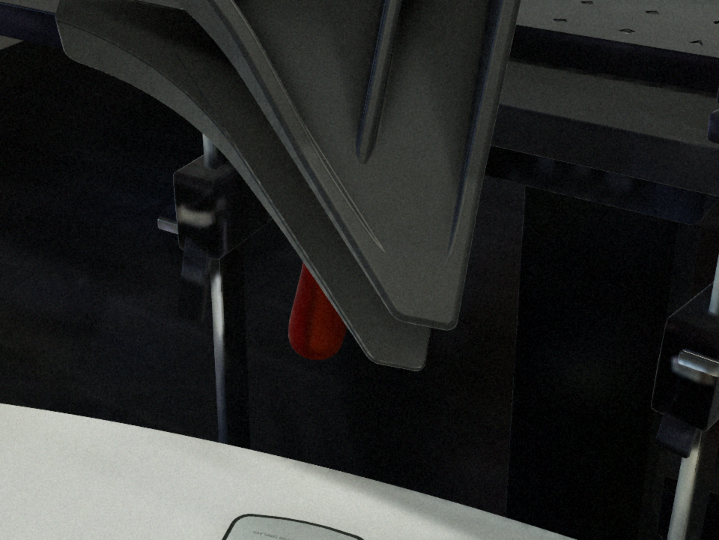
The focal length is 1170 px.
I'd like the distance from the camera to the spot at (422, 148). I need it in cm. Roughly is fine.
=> 23 centimetres
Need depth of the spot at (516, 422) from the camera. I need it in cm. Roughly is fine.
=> 57 centimetres
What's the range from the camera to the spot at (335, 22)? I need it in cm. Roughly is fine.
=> 24 centimetres
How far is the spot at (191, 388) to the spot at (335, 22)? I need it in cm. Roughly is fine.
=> 158 centimetres
